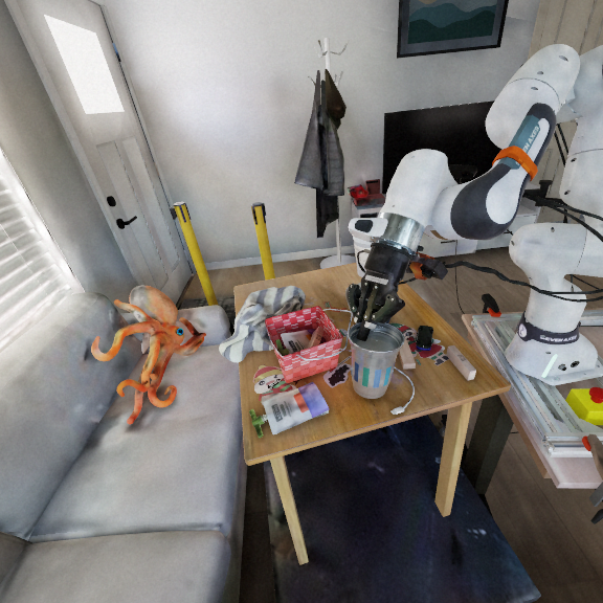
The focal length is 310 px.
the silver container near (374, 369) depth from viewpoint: 53.3 centimeters
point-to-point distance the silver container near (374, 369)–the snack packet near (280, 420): 18.9 centimeters
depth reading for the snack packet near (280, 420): 55.4 centimeters
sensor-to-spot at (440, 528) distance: 83.9 centimeters
